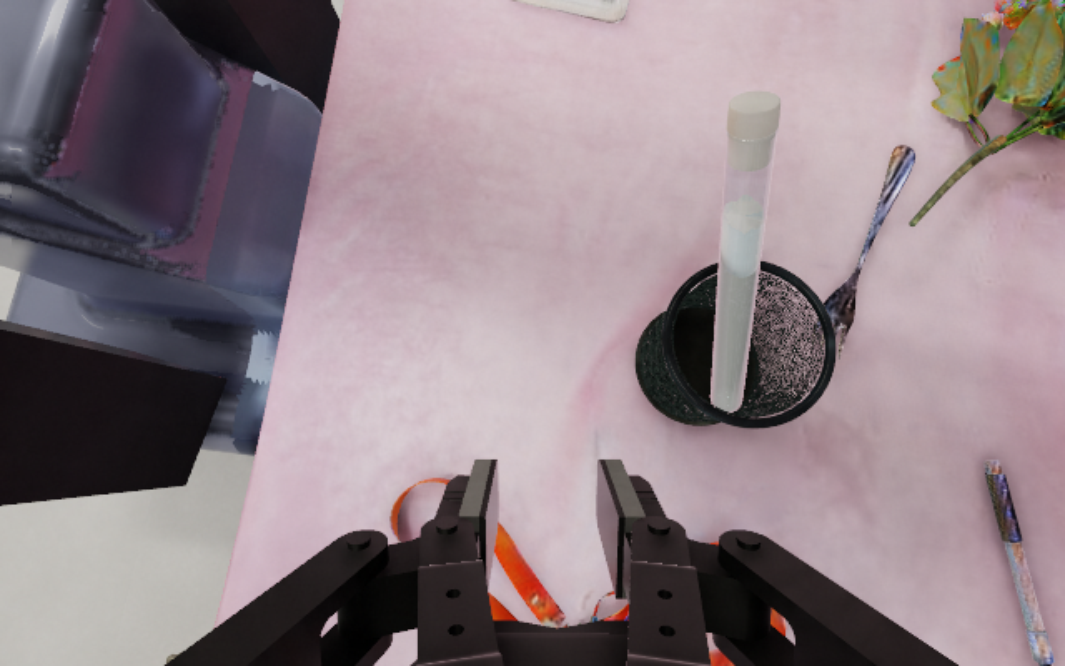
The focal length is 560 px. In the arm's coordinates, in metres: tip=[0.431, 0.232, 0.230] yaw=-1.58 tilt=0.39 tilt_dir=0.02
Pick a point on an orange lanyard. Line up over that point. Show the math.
Orange lanyard: at (510, 551)
Where the gripper would land: (543, 469)
Gap right in the image ≈ -0.022 m
Gap up in the image ≈ -0.052 m
Image right, in the arm's axes = (cos(yaw), sin(yaw)) = (cos(-1.58), sin(-1.58)) = (-0.009, -1.000)
Image up, in the arm's axes = (-sin(yaw), cos(yaw)) = (1.000, -0.009)
Move = gap right · image right + gap up · image up = -0.022 · (-0.009, -1.000) + (-0.052) · (1.000, -0.009) = (-0.052, 0.022) m
Goal = tip + move = (0.431, 0.232) + (-0.052, 0.022) = (0.379, 0.254) m
Distance to move = √((-0.052)² + 0.022²) = 0.056 m
Lined up before moving (within 0.02 m)? 0.056 ≥ 0.02, so no
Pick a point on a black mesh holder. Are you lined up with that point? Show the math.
Black mesh holder: at (689, 322)
Where the gripper would land: (543, 469)
Gap right in the image ≈ 0.103 m
Gap up in the image ≈ 0.101 m
Image right, in the arm's axes = (cos(yaw), sin(yaw)) = (cos(-1.58), sin(-1.58)) = (-0.009, -1.000)
Image up, in the arm's axes = (-sin(yaw), cos(yaw)) = (1.000, -0.009)
Move = gap right · image right + gap up · image up = 0.103 · (-0.009, -1.000) + 0.101 · (1.000, -0.009) = (0.100, -0.104) m
Goal = tip + move = (0.431, 0.232) + (0.100, -0.104) = (0.531, 0.128) m
Distance to move = √(0.100² + (-0.104)²) = 0.144 m
Lined up (within 0.02 m)? 0.144 ≥ 0.02, so no
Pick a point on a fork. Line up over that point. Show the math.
Fork: at (899, 159)
Where the gripper would land: (543, 469)
Gap right in the image ≈ 0.266 m
Gap up in the image ≈ 0.225 m
Image right, in the arm's axes = (cos(yaw), sin(yaw)) = (cos(-1.58), sin(-1.58)) = (-0.009, -1.000)
Image up, in the arm's axes = (-sin(yaw), cos(yaw)) = (1.000, -0.009)
Move = gap right · image right + gap up · image up = 0.266 · (-0.009, -1.000) + 0.225 · (1.000, -0.009) = (0.223, -0.268) m
Goal = tip + move = (0.431, 0.232) + (0.223, -0.268) = (0.654, -0.036) m
Distance to move = √(0.223² + (-0.268)²) = 0.349 m
Lined up before moving (within 0.02 m)? 0.349 ≥ 0.02, so no
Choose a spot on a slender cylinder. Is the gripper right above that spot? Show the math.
Slender cylinder: at (746, 155)
Where the gripper would land: (543, 469)
Gap right in the image ≈ 0.085 m
Gap up in the image ≈ 0.136 m
Image right, in the arm's axes = (cos(yaw), sin(yaw)) = (cos(-1.58), sin(-1.58)) = (-0.009, -1.000)
Image up, in the arm's axes = (-sin(yaw), cos(yaw)) = (1.000, -0.009)
Move = gap right · image right + gap up · image up = 0.085 · (-0.009, -1.000) + 0.136 · (1.000, -0.009) = (0.135, -0.086) m
Goal = tip + move = (0.431, 0.232) + (0.135, -0.086) = (0.566, 0.146) m
Distance to move = √(0.135² + (-0.086)²) = 0.160 m
Lined up (within 0.02 m)? 0.160 ≥ 0.02, so no
